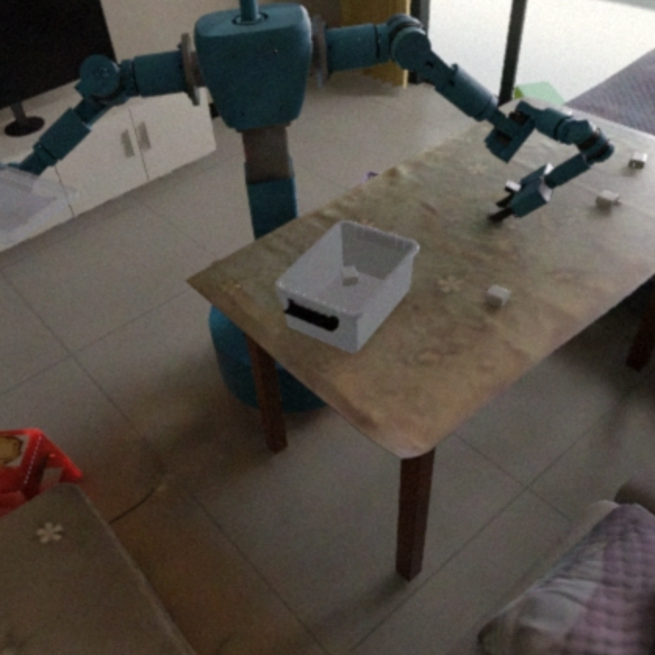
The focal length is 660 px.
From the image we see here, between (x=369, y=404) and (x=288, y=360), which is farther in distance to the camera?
(x=288, y=360)

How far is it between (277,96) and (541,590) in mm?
1289

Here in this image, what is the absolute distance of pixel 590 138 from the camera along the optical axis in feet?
5.108

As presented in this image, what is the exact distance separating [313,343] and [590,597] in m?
0.760

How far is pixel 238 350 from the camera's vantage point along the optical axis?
2179 mm

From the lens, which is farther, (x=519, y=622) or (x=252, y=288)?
(x=252, y=288)

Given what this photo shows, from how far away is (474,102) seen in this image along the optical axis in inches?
68.78

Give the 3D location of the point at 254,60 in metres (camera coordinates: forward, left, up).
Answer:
(1.611, 0.183, 0.650)

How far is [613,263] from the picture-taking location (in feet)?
5.500

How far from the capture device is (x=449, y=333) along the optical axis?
152.5 cm

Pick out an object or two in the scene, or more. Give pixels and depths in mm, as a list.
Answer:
- clear plastic box (313, 304): 1427 mm

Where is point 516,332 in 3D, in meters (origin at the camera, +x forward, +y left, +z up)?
(1.518, -0.422, -0.011)

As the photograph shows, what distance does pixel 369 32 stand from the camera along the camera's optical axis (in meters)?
1.682

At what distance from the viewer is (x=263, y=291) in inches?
65.69

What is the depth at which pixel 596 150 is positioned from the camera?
157.7cm

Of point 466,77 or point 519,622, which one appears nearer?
point 519,622

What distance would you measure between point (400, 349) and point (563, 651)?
2.178 feet

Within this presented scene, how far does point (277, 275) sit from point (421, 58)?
0.645m
